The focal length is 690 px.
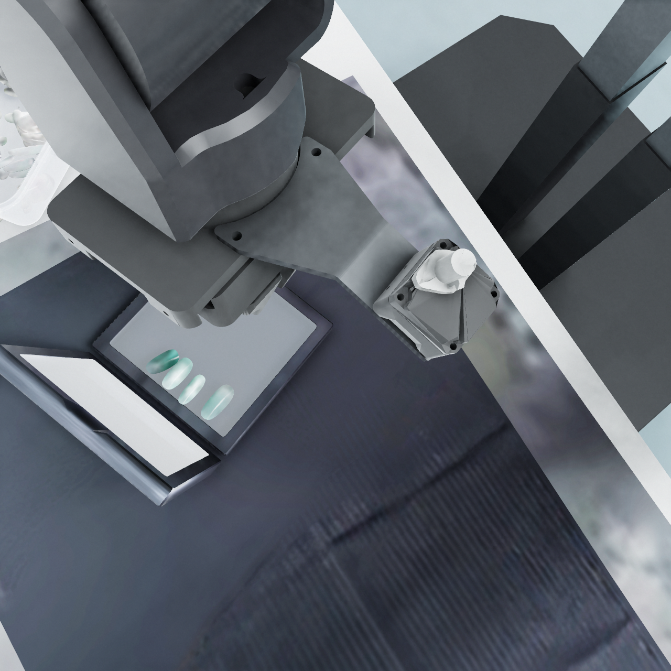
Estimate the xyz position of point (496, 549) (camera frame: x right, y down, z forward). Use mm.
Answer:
(84, 112, 360)

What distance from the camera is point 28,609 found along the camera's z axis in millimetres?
330

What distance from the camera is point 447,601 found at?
0.35 metres

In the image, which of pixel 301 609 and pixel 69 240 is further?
pixel 301 609

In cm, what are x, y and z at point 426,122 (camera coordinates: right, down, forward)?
(13.3, -31.3, 100.9)

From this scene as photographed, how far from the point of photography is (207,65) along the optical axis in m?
0.18

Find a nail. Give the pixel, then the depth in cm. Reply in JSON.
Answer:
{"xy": [177, 377], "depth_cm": 35.6}

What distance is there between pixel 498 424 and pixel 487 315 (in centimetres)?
19.7

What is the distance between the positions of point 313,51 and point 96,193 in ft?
0.81

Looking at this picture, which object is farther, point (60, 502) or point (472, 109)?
point (472, 109)

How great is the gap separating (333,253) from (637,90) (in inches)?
23.06

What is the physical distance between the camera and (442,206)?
413mm

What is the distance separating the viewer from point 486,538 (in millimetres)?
361

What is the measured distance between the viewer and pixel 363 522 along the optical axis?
356 mm

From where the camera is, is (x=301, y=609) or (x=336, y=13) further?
(x=336, y=13)

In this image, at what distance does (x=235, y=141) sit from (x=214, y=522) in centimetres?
22.9

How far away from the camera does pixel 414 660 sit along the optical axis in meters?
0.34

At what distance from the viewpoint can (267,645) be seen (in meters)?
0.34
